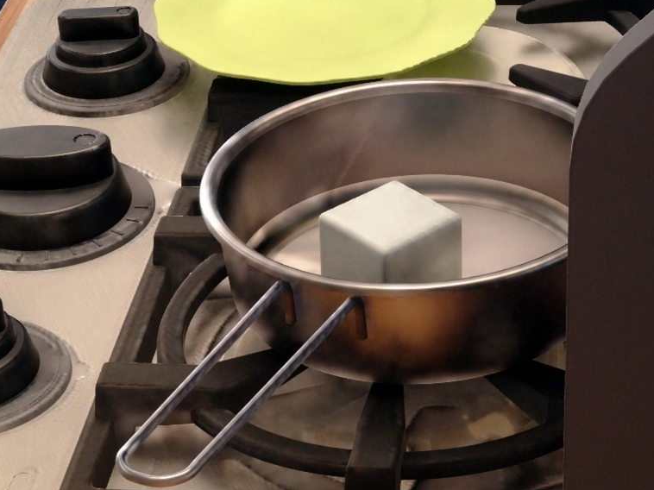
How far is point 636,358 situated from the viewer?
38.9cm

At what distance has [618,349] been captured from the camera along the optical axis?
0.388 metres

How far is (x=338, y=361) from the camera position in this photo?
0.478 meters

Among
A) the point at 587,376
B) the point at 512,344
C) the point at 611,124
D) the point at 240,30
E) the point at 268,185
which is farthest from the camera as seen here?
the point at 240,30

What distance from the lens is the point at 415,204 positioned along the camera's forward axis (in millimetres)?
498

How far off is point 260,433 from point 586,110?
14.3cm

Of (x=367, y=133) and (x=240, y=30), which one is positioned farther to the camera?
(x=240, y=30)

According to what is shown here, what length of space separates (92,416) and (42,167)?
103 mm

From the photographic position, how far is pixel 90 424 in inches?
19.43

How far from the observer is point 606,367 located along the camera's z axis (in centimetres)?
39.1

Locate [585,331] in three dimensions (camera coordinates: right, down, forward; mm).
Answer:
(45, 15, 387)

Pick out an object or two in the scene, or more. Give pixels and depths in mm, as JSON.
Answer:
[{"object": "stove knob", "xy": [97, 45], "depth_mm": 649}]

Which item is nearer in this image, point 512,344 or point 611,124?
point 611,124

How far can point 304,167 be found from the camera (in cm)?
53.9

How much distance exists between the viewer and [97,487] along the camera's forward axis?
1.582 feet

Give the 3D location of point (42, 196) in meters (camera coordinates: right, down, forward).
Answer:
(-0.074, -0.013, 0.579)

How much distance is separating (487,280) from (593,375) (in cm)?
7.1

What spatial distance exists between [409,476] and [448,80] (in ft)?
0.373
